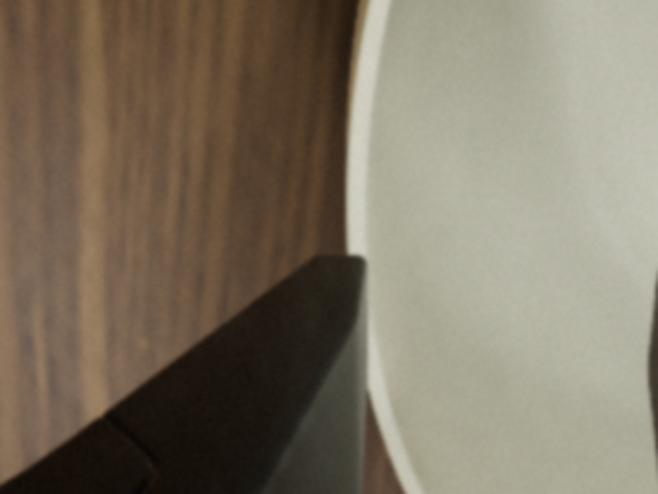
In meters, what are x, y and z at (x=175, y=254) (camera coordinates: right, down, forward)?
(-0.021, 0.001, 0.197)

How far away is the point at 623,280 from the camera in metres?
0.21

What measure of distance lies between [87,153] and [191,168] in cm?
1.4

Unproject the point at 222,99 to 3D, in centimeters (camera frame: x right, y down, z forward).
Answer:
(-1.4, -1.9, 18.9)

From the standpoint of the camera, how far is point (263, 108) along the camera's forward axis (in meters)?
0.19

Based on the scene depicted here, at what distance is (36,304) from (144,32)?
40 millimetres

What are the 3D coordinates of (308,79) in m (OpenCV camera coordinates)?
(-0.003, -0.022, 0.191)

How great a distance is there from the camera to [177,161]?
192 mm

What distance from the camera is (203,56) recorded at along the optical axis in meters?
0.19

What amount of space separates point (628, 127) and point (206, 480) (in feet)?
0.46

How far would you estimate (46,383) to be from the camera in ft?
0.66

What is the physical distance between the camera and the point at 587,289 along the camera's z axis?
21.0 centimetres

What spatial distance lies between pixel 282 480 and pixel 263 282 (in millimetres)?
128

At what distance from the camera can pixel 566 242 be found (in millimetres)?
205

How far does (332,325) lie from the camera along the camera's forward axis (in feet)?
0.30

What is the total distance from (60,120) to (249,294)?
3.6 centimetres

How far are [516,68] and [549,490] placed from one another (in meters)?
0.06

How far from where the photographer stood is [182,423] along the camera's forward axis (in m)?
0.08
